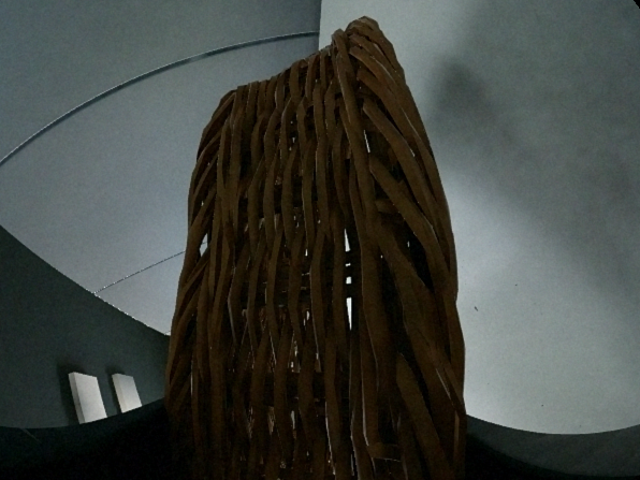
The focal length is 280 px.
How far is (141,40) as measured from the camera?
0.207 metres

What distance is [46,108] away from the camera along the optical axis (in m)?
0.186

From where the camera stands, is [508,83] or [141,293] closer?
[508,83]

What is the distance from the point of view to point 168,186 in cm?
40.5

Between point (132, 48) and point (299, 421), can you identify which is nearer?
point (299, 421)

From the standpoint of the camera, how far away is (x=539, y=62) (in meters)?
0.093

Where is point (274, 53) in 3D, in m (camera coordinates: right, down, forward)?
(-0.061, -0.255, 0.312)

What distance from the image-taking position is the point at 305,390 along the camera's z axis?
0.048 m

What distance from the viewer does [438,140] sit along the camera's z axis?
0.634ft

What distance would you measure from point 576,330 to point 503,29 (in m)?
0.197

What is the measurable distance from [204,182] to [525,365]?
0.268 m

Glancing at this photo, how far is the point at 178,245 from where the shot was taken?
0.538m

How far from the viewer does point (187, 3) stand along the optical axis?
0.201 meters

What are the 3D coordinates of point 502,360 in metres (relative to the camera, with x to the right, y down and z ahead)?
(0.173, 0.113, 0.204)

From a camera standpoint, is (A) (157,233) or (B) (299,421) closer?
(B) (299,421)

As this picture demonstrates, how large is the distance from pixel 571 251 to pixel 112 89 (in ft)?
1.523

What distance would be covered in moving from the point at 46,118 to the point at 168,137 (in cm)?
18.5
